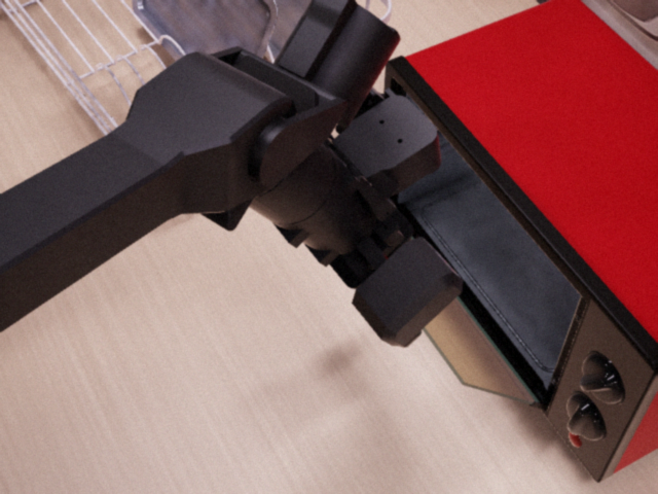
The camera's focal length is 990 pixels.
Input: How far off is the surface at column 407, row 487 from whoever took this picture? No need to be exact.
Output: 77 cm
Input: For this image, determine the depth of the white wire rack at column 104, row 124. No need to be exact.
Output: 94 cm
Input: Please compare the surface at column 494, row 475 and the surface at column 211, row 157 and say which is nearer to the camera.
Output: the surface at column 211, row 157
Input: Next: the surface at column 509, row 442 or the surface at column 357, row 282, which is closer to the camera?
Output: the surface at column 357, row 282
